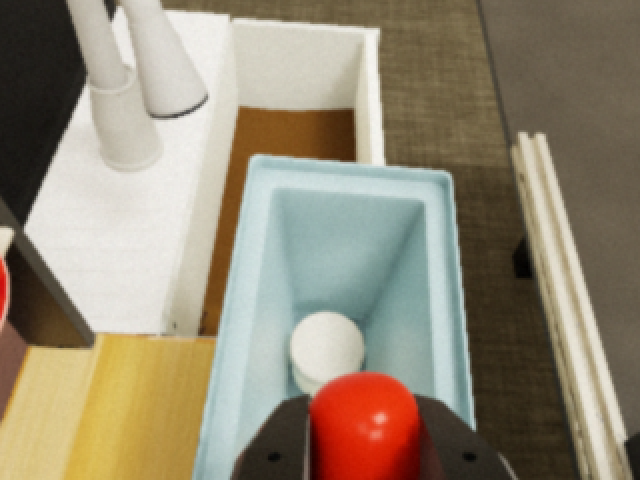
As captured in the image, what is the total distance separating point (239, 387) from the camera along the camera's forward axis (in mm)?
242

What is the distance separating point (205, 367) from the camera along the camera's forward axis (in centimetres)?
38.3

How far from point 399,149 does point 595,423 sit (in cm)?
116.3

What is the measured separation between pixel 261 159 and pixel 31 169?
234 mm

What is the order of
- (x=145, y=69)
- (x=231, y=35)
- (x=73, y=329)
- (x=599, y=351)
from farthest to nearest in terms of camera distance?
(x=231, y=35) → (x=599, y=351) → (x=73, y=329) → (x=145, y=69)

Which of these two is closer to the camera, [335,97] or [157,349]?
[157,349]

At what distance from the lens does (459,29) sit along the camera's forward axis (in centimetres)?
179.7

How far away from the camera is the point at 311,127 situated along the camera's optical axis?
0.679 metres

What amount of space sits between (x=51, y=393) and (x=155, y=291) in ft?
0.291

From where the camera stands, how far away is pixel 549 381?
45.94 inches

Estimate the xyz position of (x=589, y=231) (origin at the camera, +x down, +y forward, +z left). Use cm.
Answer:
(-0.8, 51.0, -23.4)

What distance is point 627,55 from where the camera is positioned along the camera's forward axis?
2.144 ft

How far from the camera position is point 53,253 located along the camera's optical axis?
0.424 metres

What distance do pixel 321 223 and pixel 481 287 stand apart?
1022 mm

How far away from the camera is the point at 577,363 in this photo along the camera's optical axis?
412mm

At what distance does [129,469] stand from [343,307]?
16.0cm

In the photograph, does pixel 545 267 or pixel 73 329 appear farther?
pixel 545 267

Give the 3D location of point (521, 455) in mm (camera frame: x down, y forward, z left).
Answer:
(389, 1085, -365)

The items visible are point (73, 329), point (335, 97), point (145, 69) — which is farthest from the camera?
point (335, 97)

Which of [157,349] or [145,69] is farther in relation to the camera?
[157,349]

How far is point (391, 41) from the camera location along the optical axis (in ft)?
5.726

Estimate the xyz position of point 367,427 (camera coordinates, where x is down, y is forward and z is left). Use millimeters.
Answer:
(42, 135, -11)

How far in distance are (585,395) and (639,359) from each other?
78mm
